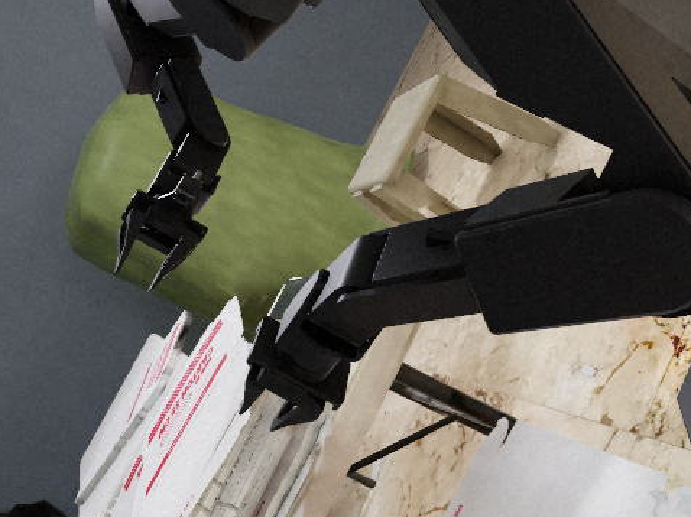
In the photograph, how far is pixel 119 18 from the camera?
1.159 metres

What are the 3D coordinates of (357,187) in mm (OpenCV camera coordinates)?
(41, -237, 2743)

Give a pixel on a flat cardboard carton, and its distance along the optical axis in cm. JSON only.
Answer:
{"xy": [174, 441], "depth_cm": 129.2}

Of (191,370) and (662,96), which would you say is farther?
(191,370)

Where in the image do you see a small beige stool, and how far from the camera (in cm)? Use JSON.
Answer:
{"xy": [389, 152], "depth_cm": 257.7}

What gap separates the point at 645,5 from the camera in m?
0.777

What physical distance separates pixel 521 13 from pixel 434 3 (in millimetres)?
62

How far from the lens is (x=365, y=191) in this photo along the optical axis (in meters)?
2.733

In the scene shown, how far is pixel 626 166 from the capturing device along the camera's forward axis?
513 mm

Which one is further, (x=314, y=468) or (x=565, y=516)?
(x=314, y=468)

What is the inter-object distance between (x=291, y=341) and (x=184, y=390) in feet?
2.325

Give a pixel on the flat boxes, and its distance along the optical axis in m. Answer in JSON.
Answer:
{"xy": [165, 364], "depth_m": 2.345}

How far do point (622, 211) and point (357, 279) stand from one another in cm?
24.8

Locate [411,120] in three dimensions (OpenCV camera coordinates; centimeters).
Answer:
(20.2, -42.4, 254.0)

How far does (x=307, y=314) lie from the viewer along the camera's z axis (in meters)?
0.749

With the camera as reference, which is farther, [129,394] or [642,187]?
[129,394]

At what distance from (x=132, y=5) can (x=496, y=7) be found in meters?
0.790

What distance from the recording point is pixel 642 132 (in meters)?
0.499

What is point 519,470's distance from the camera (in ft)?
3.107

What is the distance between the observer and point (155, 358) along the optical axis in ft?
8.571
